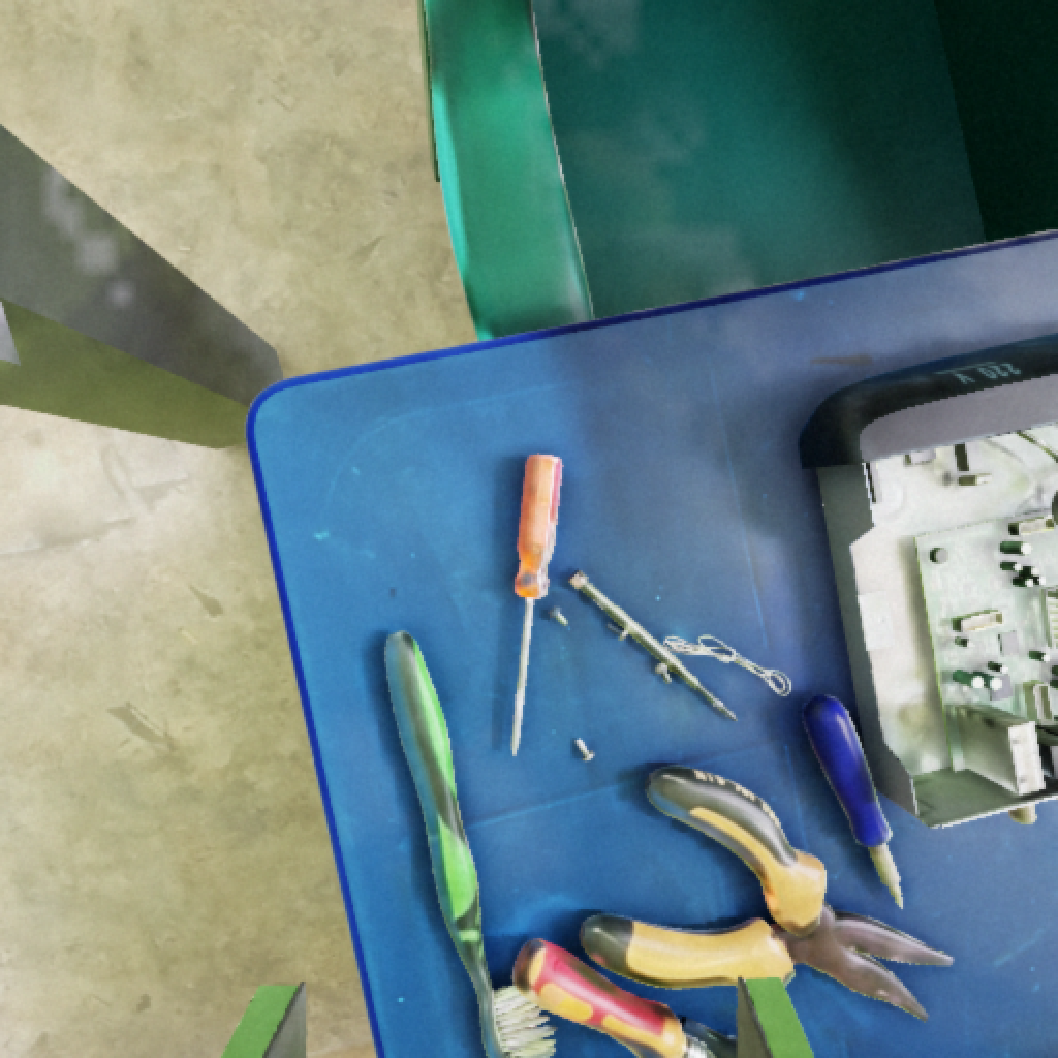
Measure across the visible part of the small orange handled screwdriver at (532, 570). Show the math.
Physical span ~ 12.6 cm
Edges: (513, 755), (545, 454)
Span in pixels = sqrt((545 - 513)**2 + (755 - 454)**2) = 303 px
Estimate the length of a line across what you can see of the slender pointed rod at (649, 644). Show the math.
Physical span ~ 9.7 cm
Edges: (572, 574), (733, 720)
Span in pixels = sqrt((733 - 572)**2 + (720 - 574)**2) = 217 px
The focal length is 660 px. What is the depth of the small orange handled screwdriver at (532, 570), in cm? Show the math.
Distance from the camera = focal length * physical span / span in pixels = 660 * 12.6 / 303 = 27.4 cm
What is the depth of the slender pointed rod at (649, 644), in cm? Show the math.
Distance from the camera = focal length * physical span / span in pixels = 660 * 9.7 / 217 = 29.5 cm
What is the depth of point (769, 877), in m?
0.282
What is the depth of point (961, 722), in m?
0.290
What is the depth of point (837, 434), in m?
0.254
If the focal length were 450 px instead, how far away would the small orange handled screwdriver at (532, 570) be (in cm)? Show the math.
Distance from the camera = focal length * physical span / span in pixels = 450 * 12.6 / 303 = 18.7 cm
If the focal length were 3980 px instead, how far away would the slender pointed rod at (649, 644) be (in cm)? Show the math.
Distance from the camera = focal length * physical span / span in pixels = 3980 * 9.7 / 217 = 177.9 cm
